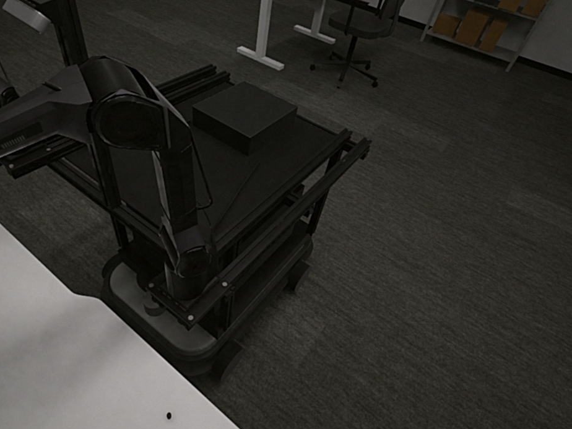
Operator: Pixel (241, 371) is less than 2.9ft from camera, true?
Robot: nope
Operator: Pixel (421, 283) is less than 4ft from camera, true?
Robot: nope
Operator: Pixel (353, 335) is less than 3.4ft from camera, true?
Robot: nope
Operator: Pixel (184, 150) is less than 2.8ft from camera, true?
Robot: yep
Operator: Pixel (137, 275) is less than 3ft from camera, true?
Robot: nope
